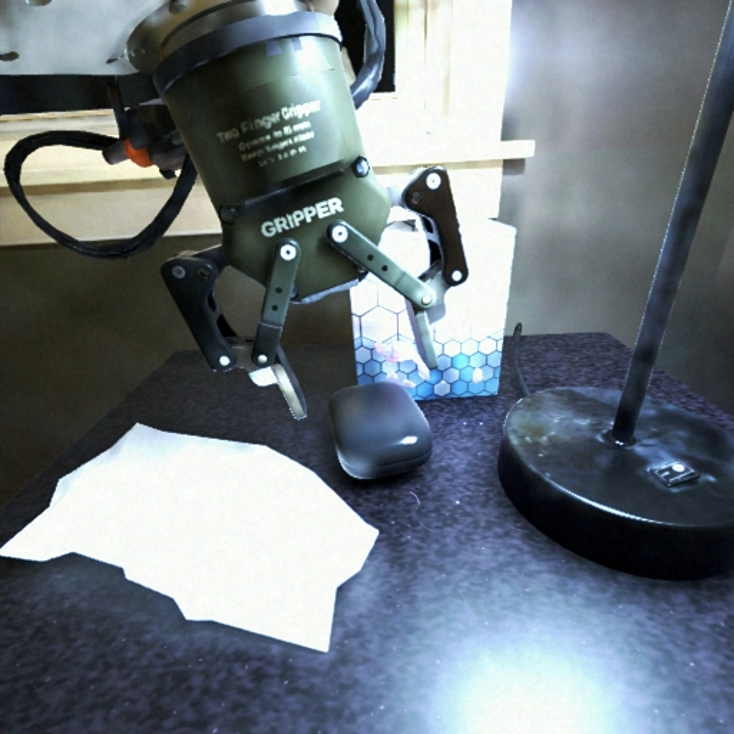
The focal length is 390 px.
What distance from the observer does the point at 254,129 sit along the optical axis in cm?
14.0

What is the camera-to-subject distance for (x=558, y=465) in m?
0.193

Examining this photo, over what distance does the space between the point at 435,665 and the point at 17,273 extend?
0.637 metres

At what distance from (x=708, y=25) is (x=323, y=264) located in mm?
526

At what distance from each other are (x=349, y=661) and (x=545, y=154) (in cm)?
51.7

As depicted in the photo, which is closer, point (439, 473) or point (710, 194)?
point (439, 473)

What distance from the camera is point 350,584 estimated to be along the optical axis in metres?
0.177

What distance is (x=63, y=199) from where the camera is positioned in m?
0.449

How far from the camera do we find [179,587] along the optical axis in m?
0.167

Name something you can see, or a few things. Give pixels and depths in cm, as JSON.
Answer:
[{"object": "black computer mouse", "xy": [372, 413], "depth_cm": 24.0}, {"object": "table lamp", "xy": [627, 508], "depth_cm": 16.7}]

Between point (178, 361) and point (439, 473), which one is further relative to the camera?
point (178, 361)

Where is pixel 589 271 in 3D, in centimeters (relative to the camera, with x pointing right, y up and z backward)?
(29.5, 12.6, -51.2)

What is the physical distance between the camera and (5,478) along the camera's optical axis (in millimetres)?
648

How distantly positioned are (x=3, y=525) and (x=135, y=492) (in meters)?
0.078

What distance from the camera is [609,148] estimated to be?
44.9cm

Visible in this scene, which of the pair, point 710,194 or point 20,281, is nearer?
point 710,194

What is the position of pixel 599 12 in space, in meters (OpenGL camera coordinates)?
(0.237, 0.361, -0.394)

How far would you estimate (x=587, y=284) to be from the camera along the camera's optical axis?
52.0 cm
